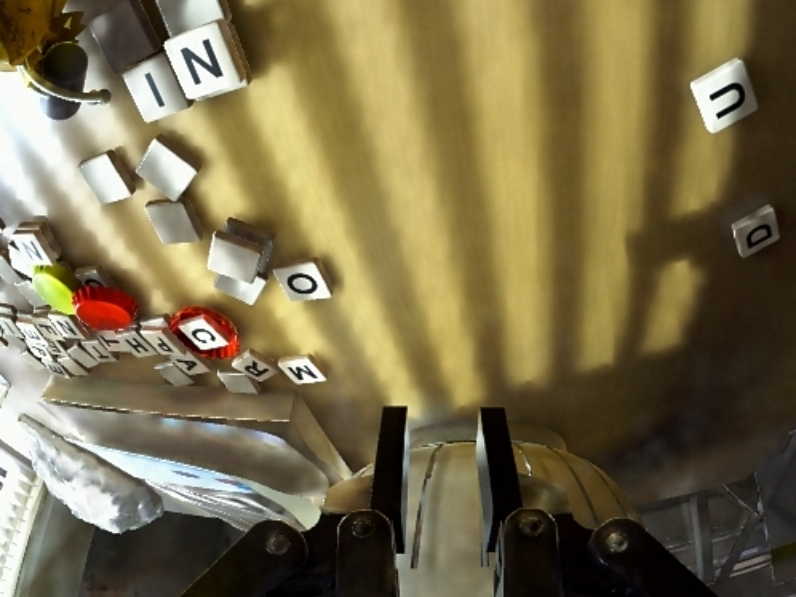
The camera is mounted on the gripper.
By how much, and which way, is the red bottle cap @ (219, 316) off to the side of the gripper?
left by 0.094 metres
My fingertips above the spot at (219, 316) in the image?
no
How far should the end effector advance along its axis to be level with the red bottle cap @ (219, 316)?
0.058 metres
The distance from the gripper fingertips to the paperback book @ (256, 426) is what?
0.137 metres
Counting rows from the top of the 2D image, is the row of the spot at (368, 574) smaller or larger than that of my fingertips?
larger
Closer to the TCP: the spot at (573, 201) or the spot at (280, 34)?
the spot at (573, 201)
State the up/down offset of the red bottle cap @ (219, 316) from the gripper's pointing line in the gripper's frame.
up by 0.003 metres
